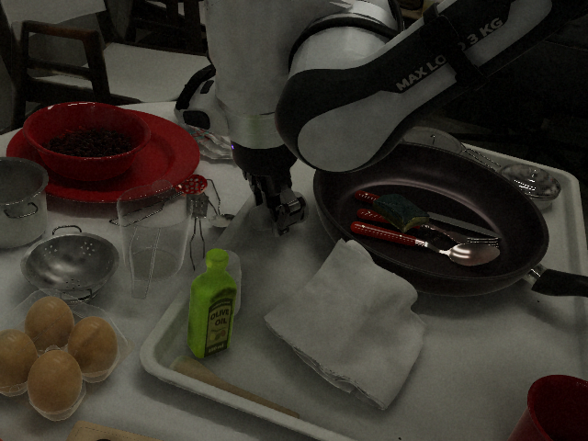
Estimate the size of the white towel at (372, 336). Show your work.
True span ≈ 14.4 cm
Edges: (308, 281), (411, 369)
Span in pixels = √((411 - 308)² + (369 - 281)²) = 135 px
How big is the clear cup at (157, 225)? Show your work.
True span ≈ 11.0 cm
Edges: (152, 184), (164, 280)
Span in pixels = √((164 - 152)² + (280 - 184)²) = 97 px
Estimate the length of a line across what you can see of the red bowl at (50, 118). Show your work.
True span ≈ 14.8 cm
Edges: (28, 141), (148, 141)
Span in pixels = 148 - 28 = 120 px
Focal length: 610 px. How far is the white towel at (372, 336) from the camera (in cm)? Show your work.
Depth = focal length × true span / span in pixels = 610 × 14.4 / 135 = 65.1 cm
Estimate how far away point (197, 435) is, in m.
0.547
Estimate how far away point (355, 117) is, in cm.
46.0
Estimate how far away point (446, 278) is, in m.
0.687
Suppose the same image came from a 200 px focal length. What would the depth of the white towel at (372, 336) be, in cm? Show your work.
Depth = focal length × true span / span in pixels = 200 × 14.4 / 135 = 21.3 cm
